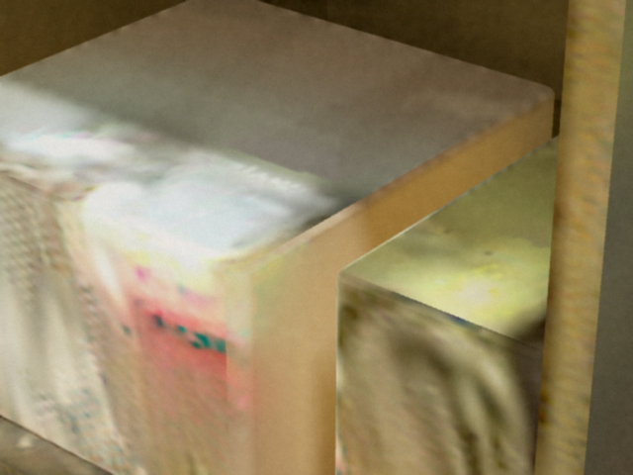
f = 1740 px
**Can you tell how far the spot at pixel 202,407 is from the camera? (Unit: millimeters)**
705 mm

**Say how far the spot at pixel 49,303 is from the spot at pixel 202,407. (Unit: millimeters)**
89 mm

**Which lies at the greater depth: the spot at pixel 153,263 or the spot at pixel 54,102?**
the spot at pixel 54,102

**How far away from the viewer does the spot at pixel 209,392 sit? (Unit: millimeters)**
699 mm

**Depth difference? the spot at pixel 225,5 vs. the spot at pixel 117,360. (Unit: millimeters)**
183 mm

